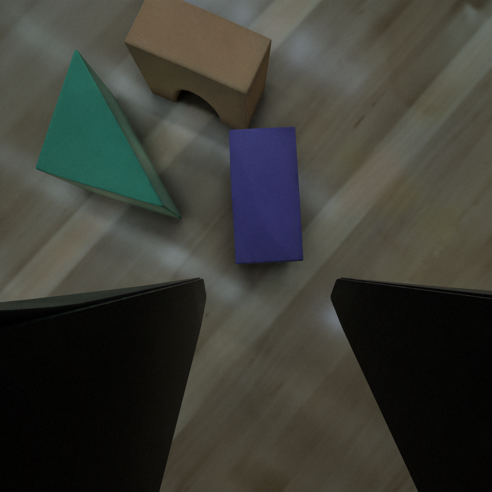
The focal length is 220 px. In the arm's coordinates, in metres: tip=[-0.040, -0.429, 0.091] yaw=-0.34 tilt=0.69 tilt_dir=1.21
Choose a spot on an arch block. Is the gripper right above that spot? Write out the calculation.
Arch block: at (187, 44)
Spot straight below the gripper: (258, 274)
Error right in the image ≈ -0.042 m
Error up in the image ≈ 0.133 m
Image right, in the arm's axes = (cos(yaw), sin(yaw)) = (cos(-0.34), sin(-0.34)) = (0.943, -0.333)
Image up, in the arm's axes = (-sin(yaw), cos(yaw)) = (0.333, 0.943)
Move = error right × image right + error up × image up = -0.042 × (0.943, -0.333) + 0.133 × (0.333, 0.943) = (0.005, 0.139) m
Goal = tip + move = (-0.040, -0.429) + (0.005, 0.139) = (-0.035, -0.290) m
Length of the move = √(0.005² + 0.139²) = 0.139 m
Lined up (within 0.02 m)? 0.139 ≥ 0.02, so no
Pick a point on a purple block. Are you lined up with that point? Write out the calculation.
Purple block: at (251, 164)
Spot straight below the gripper: (258, 274)
Error right in the image ≈ -0.007 m
Error up in the image ≈ 0.063 m
Image right, in the arm's axes = (cos(yaw), sin(yaw)) = (cos(-0.34), sin(-0.34)) = (0.943, -0.333)
Image up, in the arm's axes = (-sin(yaw), cos(yaw)) = (0.333, 0.943)
Move = error right × image right + error up × image up = -0.007 × (0.943, -0.333) + 0.063 × (0.333, 0.943) = (0.014, 0.062) m
Goal = tip + move = (-0.040, -0.429) + (0.014, 0.062) = (-0.026, -0.367) m
Length of the move = √(0.014² + 0.062²) = 0.064 m
Lined up (within 0.02 m)? 0.064 ≥ 0.02, so no
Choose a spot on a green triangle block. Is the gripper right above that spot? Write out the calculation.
Green triangle block: at (81, 121)
Spot straight below the gripper: (258, 274)
Error right in the image ≈ -0.100 m
Error up in the image ≈ 0.088 m
Image right, in the arm's axes = (cos(yaw), sin(yaw)) = (cos(-0.34), sin(-0.34)) = (0.943, -0.333)
Image up, in the arm's axes = (-sin(yaw), cos(yaw)) = (0.333, 0.943)
Move = error right × image right + error up × image up = -0.100 × (0.943, -0.333) + 0.088 × (0.333, 0.943) = (-0.065, 0.116) m
Goal = tip + move = (-0.040, -0.429) + (-0.065, 0.116) = (-0.105, -0.313) m
Length of the move = √((-0.065)² + 0.116²) = 0.133 m
Lined up (within 0.02 m)? 0.133 ≥ 0.02, so no
